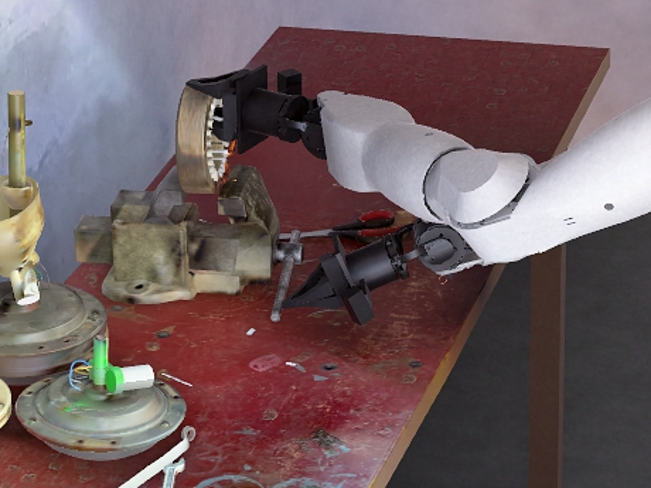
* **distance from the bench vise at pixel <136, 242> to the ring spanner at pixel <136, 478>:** 1.7 ft
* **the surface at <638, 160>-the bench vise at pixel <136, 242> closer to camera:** the surface at <638, 160>
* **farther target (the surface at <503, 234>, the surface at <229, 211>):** the surface at <229, 211>
